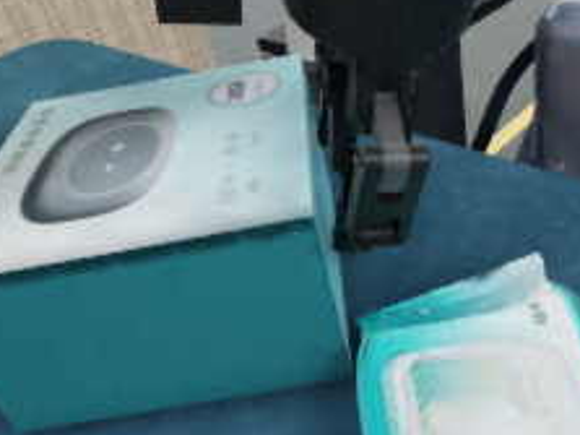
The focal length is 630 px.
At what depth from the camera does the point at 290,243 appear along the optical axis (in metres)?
0.24

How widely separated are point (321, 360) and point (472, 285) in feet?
0.25

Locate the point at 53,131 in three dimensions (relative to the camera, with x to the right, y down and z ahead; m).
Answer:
(-0.122, -0.045, 0.348)

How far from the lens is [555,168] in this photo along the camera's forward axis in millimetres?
577

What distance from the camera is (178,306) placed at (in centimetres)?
26.4

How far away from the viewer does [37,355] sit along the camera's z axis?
280 mm

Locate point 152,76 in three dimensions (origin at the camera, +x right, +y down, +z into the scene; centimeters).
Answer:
(-13.3, -14.1, 65.4)

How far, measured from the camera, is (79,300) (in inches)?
10.29

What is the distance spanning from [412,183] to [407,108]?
3.0cm

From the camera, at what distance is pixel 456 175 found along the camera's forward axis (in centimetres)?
39.9

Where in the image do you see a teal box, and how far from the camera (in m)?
(128, 186), 0.285 m

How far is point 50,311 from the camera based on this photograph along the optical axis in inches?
10.42

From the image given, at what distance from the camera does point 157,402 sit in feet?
0.98

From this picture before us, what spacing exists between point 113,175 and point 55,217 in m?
0.03
